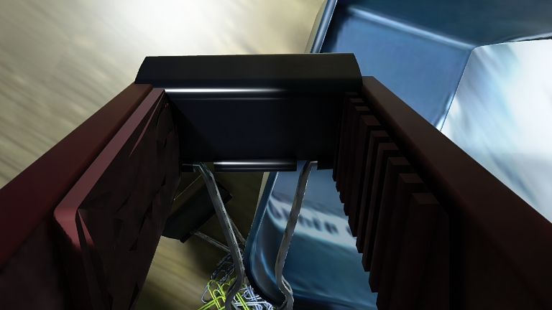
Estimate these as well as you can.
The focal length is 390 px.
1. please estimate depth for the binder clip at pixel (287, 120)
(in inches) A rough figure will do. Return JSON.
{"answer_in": 3}
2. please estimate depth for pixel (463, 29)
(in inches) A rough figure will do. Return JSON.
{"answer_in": 7}
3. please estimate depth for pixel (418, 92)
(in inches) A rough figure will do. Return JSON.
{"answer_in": 8}
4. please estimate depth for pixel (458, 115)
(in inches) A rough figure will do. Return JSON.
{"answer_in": 8}
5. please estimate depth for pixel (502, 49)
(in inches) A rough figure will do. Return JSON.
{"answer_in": 7}
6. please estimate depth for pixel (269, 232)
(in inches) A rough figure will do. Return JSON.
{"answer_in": 7}
